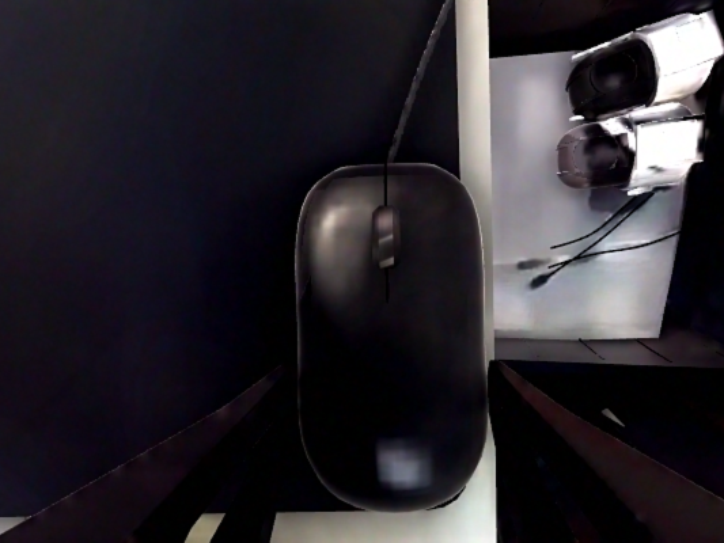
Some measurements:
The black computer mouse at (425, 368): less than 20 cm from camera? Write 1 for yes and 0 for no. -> 1
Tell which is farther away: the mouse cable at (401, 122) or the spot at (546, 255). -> The spot at (546, 255).
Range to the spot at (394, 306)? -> 8.3 cm.
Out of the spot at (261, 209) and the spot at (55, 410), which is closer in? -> The spot at (261, 209).
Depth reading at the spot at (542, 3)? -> 56.0 cm.
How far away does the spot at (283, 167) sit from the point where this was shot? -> 11.6 cm.
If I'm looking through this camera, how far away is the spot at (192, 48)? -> 11.3 cm.
